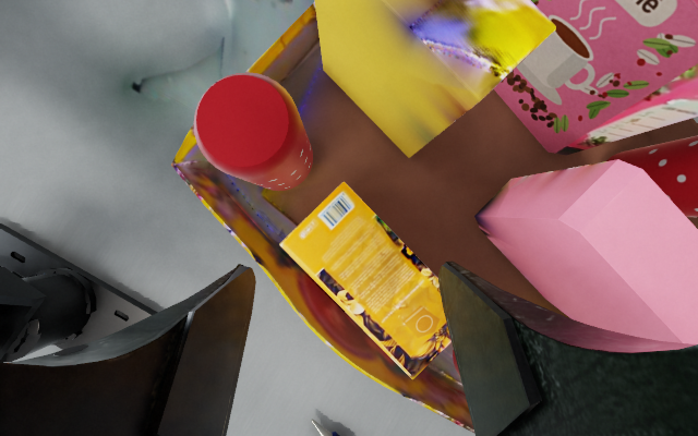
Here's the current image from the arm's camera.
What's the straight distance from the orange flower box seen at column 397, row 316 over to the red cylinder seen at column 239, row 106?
165 millimeters
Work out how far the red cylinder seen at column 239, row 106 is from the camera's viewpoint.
189 millimeters
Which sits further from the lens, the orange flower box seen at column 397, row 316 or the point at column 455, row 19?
The orange flower box seen at column 397, row 316
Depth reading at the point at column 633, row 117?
227 millimeters
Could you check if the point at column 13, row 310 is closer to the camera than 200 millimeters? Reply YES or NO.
NO
